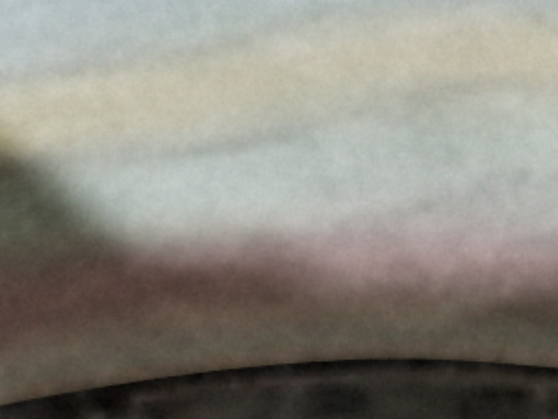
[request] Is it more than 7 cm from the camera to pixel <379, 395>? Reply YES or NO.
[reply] YES.
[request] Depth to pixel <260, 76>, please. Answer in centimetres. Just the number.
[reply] 13.6
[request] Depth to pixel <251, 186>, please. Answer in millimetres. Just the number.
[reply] 135
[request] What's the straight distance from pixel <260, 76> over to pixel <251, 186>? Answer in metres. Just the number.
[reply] 0.011
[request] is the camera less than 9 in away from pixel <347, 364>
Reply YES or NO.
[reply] YES.
